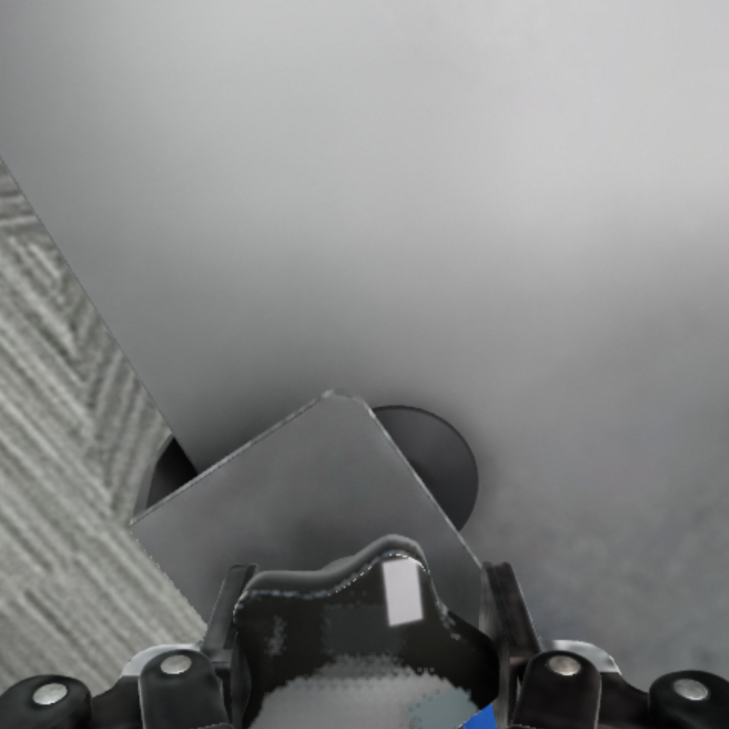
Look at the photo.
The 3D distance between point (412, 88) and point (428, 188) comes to 2.6 centimetres.
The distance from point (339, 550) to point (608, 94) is 13.6 centimetres.
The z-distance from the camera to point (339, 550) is 19.0 centimetres.
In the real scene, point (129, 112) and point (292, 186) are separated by 4.6 centimetres, point to point.
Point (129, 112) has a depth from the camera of 21.7 centimetres.
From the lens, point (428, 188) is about 22.2 centimetres away.
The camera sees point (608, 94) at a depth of 21.8 centimetres.
